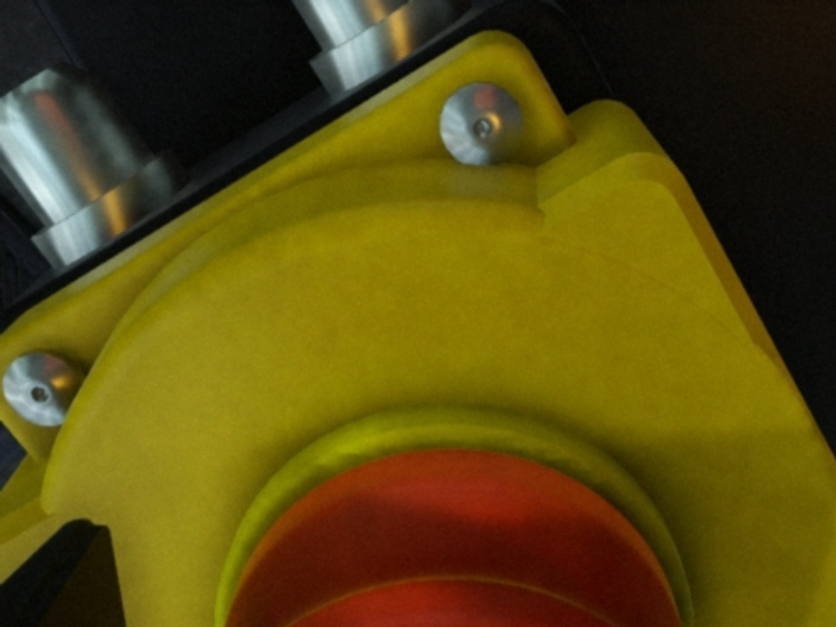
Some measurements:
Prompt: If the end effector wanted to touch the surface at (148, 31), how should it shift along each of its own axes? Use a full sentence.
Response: Getting the fingertips onto the surface at (148, 31) requires moving 4.5 cm to the left, 3.1 cm up and 7.4 cm forward.

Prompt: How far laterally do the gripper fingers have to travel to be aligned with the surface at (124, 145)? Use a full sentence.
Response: With respect to the gripper tips, the lateral displacement of the surface at (124, 145) is 4.2 cm to the left.

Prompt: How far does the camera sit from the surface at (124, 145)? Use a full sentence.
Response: The z-distance from the camera to the surface at (124, 145) is 12.7 cm.

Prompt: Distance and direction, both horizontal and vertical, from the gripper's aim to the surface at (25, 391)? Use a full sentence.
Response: Aligning the claw with the surface at (25, 391) in the tool frame takes 4.5 cm to the left and 0.6 cm up.

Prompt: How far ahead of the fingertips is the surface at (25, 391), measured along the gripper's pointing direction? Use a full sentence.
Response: The axial distance from the jaws to the surface at (25, 391) is 2.3 cm.

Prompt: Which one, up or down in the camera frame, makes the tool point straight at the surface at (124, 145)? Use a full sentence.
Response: To face the surface at (124, 145) head-on, the arm should shift in its camera frame up.

